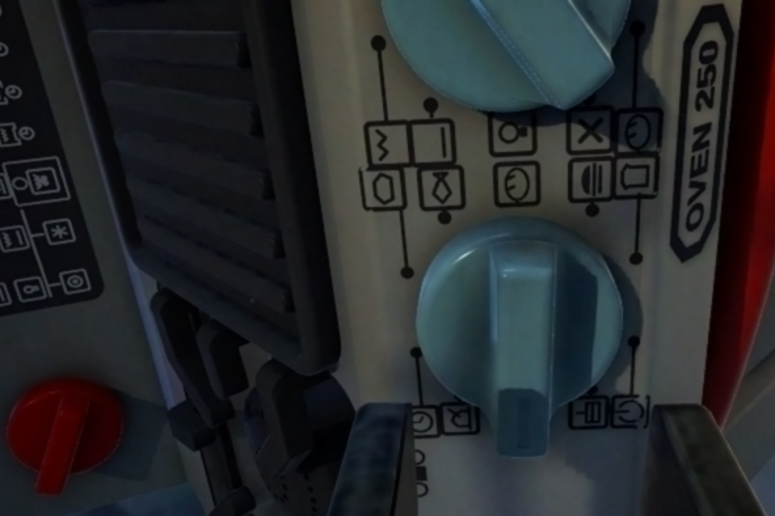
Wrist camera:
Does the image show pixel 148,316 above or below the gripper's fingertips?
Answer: Above
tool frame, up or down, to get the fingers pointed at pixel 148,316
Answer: Down
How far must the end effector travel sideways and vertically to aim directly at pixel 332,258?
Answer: Left 3.8 centimetres, up 0.7 centimetres
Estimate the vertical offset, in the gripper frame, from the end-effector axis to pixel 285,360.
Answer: Down 2.2 centimetres
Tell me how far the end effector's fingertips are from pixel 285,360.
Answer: 8.5 centimetres
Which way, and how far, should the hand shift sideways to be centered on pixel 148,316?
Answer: Left 13.7 centimetres
